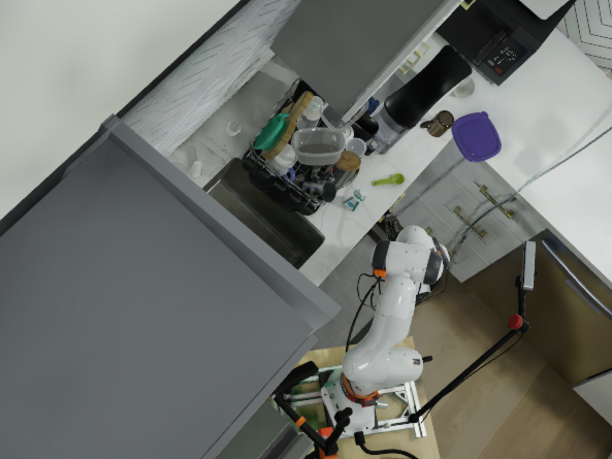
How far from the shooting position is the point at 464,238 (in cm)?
515.7

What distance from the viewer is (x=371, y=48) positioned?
378.3 cm

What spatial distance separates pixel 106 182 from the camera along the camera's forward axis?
2.838 m

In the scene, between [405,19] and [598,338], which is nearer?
[405,19]

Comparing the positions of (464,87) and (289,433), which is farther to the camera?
(464,87)

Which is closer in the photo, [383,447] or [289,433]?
[289,433]

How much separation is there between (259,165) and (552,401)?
1882 mm

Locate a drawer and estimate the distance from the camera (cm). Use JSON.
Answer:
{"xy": [447, 192], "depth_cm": 500.7}

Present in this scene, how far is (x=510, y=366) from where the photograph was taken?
5.529 metres

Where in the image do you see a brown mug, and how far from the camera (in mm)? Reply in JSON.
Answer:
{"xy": [447, 122], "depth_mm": 4568}

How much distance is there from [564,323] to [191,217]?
2.586m

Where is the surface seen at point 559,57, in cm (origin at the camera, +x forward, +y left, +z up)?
(491.4, -93.3, 63.3)

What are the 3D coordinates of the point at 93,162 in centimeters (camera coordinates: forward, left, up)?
(284.2, 44.7, 14.1)

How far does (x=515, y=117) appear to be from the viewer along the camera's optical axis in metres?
4.773

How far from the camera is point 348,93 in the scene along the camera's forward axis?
4019mm

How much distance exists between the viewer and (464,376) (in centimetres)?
435.3

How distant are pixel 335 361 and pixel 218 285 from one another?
168.0cm

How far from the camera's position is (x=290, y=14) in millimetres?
3920

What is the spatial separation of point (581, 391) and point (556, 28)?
1.473 metres
